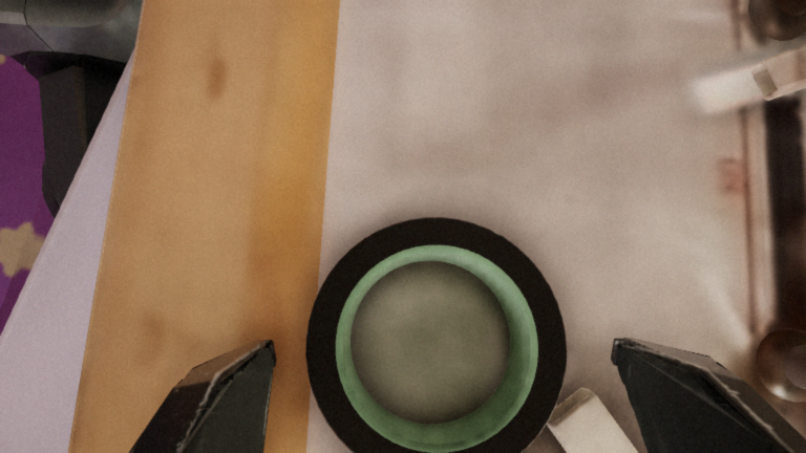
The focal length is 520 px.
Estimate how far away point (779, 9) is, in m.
0.134
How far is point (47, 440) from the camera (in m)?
0.137
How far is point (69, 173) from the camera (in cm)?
28.6
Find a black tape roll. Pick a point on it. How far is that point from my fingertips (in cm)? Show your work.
Where the fingertips would meet: at (443, 352), depth ≈ 10.6 cm
Black tape roll: at (544, 325), depth ≈ 10.5 cm
Ahead = object depth - fingertip depth = 10.5 - 10.6 = -0.1 cm
Right of the fingertips ≈ 2.0 cm
Down from the fingertips ≈ -0.6 cm
Straight-line distance = sqrt(ahead^2 + right^2 + down^2) = sqrt((-0.1)^2 + 2.0^2 + (-0.6)^2) = 2.1 cm
